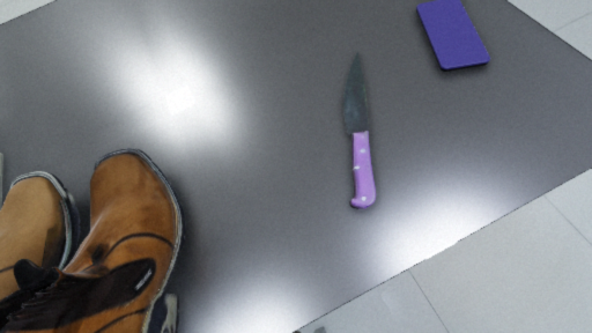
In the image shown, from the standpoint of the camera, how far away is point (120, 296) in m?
0.261

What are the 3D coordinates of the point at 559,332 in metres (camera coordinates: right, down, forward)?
(0.851, 0.536, 0.881)

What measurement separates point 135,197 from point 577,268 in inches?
53.48

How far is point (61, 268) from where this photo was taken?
1.227ft

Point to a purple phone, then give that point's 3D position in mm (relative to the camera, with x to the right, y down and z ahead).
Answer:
[461, 50], at (264, -185, 433)

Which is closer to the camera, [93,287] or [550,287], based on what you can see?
[93,287]

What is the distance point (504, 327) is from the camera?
2.971 ft

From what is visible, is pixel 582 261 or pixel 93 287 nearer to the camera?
pixel 93 287

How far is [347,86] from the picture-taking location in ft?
1.452

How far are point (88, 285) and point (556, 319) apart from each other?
4.238ft

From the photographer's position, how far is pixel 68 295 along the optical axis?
219 millimetres

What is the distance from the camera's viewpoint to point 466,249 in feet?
3.335

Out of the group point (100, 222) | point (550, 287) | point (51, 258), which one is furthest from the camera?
point (550, 287)

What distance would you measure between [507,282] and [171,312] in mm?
1113

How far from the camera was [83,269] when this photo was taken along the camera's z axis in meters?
0.257

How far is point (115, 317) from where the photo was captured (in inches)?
10.25

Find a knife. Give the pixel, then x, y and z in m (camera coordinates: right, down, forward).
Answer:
(365, 187), at (0.093, 0.029, 0.363)

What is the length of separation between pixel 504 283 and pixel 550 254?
0.662 ft

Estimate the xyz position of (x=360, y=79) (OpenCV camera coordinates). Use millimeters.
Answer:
(105, -142, 444)
